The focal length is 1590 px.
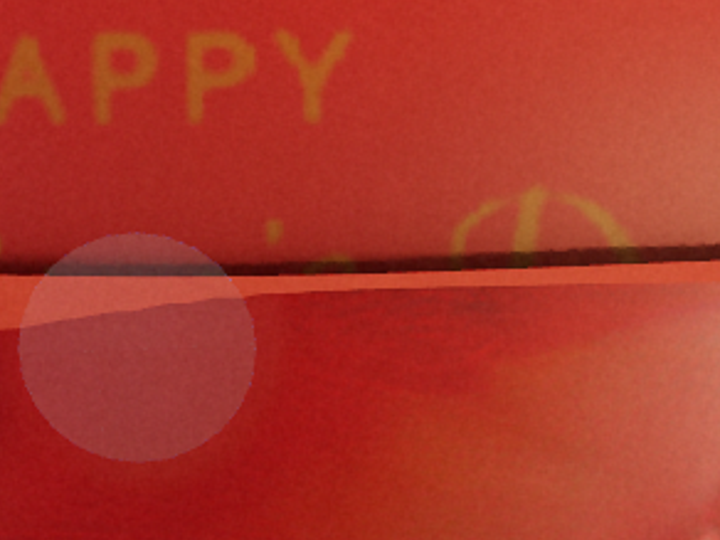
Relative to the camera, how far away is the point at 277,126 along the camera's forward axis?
0.163 m

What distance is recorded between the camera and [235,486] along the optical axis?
0.164 metres

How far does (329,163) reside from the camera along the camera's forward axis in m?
0.164

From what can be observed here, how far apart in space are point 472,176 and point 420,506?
34mm

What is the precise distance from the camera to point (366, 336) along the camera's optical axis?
16.2 centimetres

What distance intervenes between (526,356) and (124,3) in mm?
54

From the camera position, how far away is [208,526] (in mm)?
164

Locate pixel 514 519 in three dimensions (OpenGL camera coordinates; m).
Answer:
(0.016, -0.026, -0.166)

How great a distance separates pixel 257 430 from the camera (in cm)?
16.3

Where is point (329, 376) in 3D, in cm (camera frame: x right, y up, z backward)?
(-0.3, -1.1, -16.2)

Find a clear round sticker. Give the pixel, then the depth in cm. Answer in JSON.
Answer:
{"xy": [94, 351], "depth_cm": 15.7}

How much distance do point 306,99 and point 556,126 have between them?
0.026 m

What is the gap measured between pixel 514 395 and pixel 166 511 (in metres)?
0.038

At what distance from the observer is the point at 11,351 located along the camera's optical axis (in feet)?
0.527

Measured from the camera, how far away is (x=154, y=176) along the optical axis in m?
0.163
